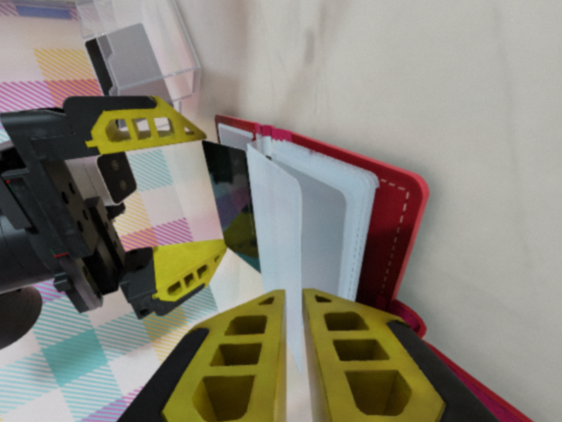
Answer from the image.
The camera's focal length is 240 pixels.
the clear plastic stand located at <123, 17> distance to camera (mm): 174
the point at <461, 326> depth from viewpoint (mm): 61
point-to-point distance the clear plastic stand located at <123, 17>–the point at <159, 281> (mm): 184
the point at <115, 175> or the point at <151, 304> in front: point at <151, 304>
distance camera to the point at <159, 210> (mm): 591
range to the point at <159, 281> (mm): 164
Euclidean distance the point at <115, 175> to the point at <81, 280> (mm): 100
